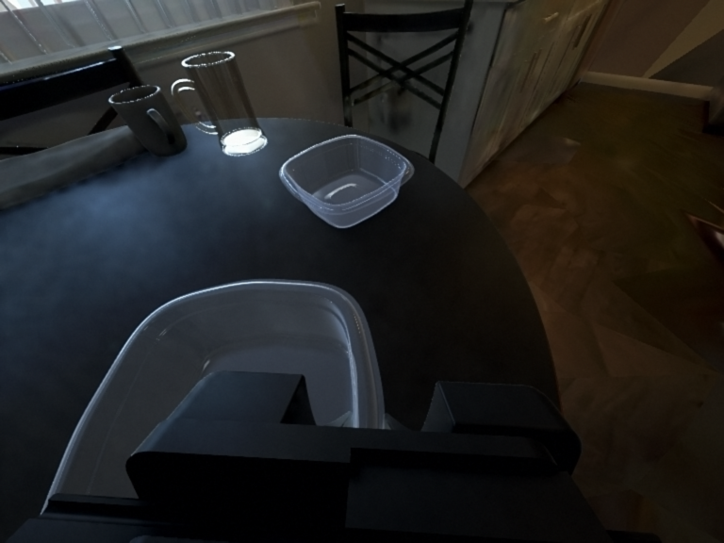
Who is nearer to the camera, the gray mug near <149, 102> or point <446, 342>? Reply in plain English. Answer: Measured from the camera, the closer of the gray mug near <149, 102> and point <446, 342> is point <446, 342>.
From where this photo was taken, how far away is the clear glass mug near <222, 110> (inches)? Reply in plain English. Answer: From the lens, the clear glass mug near <222, 110> is about 18.6 inches away.
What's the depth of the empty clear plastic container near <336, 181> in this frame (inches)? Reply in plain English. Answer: Along the camera's viewing axis, the empty clear plastic container near <336, 181> is 17.9 inches out.
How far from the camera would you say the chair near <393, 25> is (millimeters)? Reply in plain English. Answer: The distance from the camera to the chair near <393, 25> is 918 millimeters.
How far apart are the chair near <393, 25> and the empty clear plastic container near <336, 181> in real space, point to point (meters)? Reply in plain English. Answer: Measured in 3D, the distance from the chair near <393, 25> to the empty clear plastic container near <336, 181> is 0.876 meters.
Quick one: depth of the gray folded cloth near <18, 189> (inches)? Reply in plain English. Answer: The camera sees the gray folded cloth near <18, 189> at a depth of 18.1 inches.
